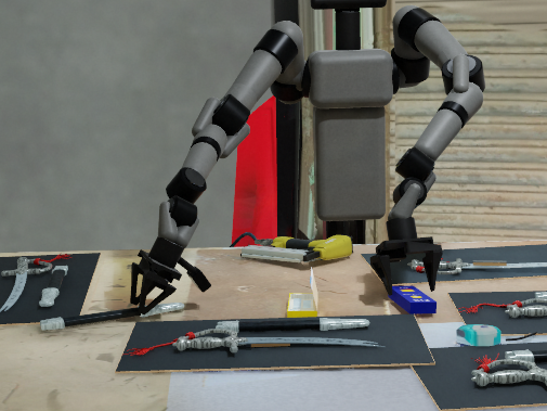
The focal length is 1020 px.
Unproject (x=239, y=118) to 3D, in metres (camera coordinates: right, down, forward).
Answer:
(-0.073, -0.188, 2.203)

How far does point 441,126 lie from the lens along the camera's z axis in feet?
6.858

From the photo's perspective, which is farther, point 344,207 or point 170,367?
point 344,207

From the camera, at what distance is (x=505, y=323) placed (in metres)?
1.855

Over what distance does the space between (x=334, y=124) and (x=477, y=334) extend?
2.764ft

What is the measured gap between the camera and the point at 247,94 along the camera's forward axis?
225.1 cm

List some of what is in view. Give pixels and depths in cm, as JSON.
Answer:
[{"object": "blue wood glue box", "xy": [408, 303], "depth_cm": 191.2}, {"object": "teal tape measure", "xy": [473, 332], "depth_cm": 174.3}]

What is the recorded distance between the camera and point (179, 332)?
184.4 cm

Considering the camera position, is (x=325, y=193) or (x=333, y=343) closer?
(x=333, y=343)

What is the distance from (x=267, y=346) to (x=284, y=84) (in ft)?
2.858

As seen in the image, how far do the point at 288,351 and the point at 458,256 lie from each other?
72.7cm

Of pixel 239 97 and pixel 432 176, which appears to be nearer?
pixel 432 176

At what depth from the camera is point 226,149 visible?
2.192m

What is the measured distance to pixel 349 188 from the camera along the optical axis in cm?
247.9

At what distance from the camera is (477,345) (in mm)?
1741

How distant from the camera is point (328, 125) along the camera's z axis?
2.445 meters

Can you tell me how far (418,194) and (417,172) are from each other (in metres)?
0.050

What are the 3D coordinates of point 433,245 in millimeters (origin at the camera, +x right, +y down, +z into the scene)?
(313, 78, 1994)
